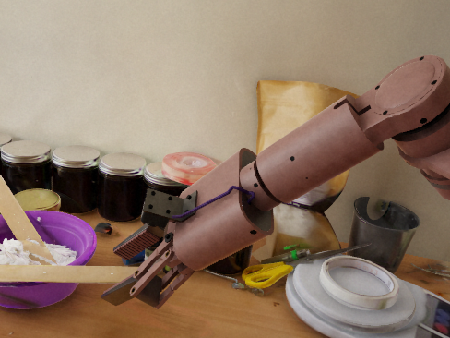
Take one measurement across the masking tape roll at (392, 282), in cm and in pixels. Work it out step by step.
Actual size ≈ 9.1 cm
Edge pixels: (321, 272), (397, 295)
Size in pixels = √((397 − 321)² + (295 − 272)²) = 79 px
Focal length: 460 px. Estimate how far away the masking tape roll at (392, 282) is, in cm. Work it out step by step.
Depth = focal length × actual size ÷ size in pixels = 460 × 9.1 ÷ 79 = 53.0 cm
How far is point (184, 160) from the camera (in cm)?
71.7
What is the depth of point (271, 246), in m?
0.679
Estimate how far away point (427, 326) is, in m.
0.550
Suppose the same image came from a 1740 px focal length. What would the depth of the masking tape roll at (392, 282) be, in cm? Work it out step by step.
Depth = focal length × actual size ÷ size in pixels = 1740 × 9.1 ÷ 79 = 200.4 cm
